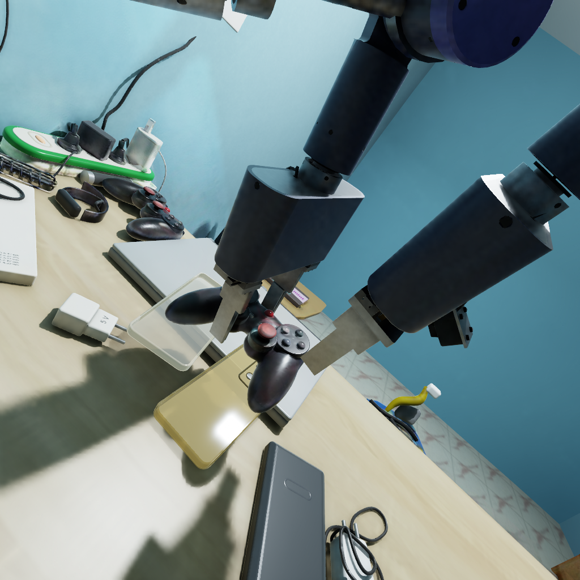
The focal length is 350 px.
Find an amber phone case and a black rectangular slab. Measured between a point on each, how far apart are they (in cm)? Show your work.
Amber phone case: pixel (206, 433), depth ≈ 35.6 cm
Black rectangular slab: pixel (292, 485), depth ≈ 36.2 cm
Offset across the image ≈ 10.5 cm
Depth offset = 36.2 − 35.6 = 0.6 cm
Total distance = √(offset across the image² + depth offset²) = √(10.5² + 0.6²) = 10.5 cm
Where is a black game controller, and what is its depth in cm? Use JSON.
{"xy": [259, 328], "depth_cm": 34.9}
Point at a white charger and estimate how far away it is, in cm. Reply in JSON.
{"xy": [142, 139], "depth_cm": 66.2}
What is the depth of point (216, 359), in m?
0.449
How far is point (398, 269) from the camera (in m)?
0.193
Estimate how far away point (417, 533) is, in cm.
45.1
